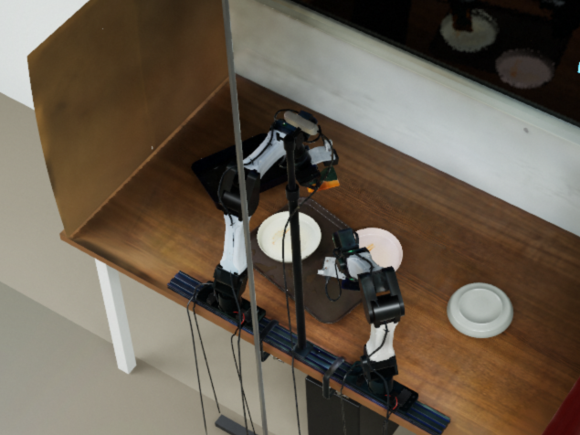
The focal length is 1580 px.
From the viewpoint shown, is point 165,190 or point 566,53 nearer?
point 566,53

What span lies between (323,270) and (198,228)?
48.9cm

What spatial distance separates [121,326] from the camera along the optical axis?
4998 millimetres

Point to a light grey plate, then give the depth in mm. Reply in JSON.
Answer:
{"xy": [470, 306], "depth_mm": 4373}

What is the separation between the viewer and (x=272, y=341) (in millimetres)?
4328

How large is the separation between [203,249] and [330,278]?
17.80 inches

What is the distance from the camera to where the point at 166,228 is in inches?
181.95

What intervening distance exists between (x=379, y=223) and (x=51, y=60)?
1.094 meters

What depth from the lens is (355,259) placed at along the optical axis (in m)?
4.044

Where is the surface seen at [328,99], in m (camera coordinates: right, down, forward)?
(0.117, -0.361, 4.820)

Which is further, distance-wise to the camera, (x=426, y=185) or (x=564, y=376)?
(x=426, y=185)

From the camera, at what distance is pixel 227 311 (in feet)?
14.316

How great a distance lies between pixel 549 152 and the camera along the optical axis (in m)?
4.375

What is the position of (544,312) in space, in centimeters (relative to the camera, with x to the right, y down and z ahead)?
(70.6, 26.2, 438.0)

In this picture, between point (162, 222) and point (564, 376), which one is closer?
point (564, 376)

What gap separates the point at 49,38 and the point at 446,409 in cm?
142.1

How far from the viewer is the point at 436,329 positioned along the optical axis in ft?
14.292

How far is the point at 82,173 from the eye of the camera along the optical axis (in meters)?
4.537
